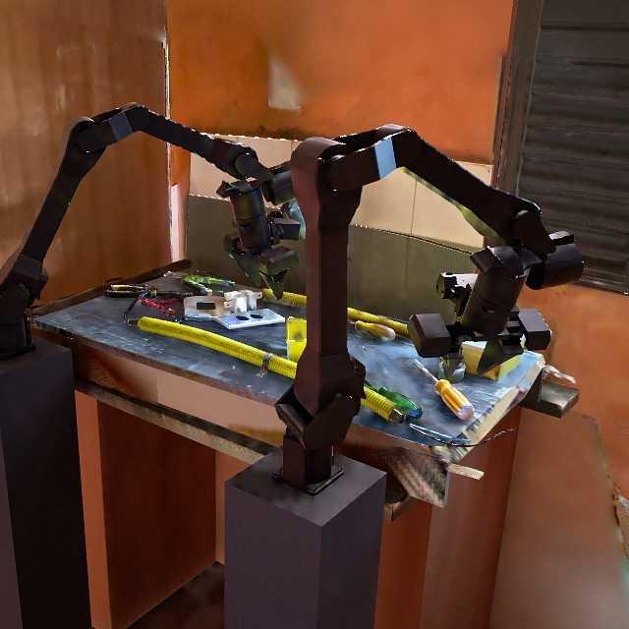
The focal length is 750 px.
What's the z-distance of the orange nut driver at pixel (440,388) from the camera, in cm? 111 centimeters
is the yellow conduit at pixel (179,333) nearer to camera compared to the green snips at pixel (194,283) Yes
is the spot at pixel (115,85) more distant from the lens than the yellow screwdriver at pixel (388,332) Yes
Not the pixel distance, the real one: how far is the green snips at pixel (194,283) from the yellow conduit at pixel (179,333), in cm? 30 centimeters
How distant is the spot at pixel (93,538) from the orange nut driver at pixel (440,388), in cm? 108 centimeters
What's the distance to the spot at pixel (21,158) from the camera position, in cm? 172 centimeters
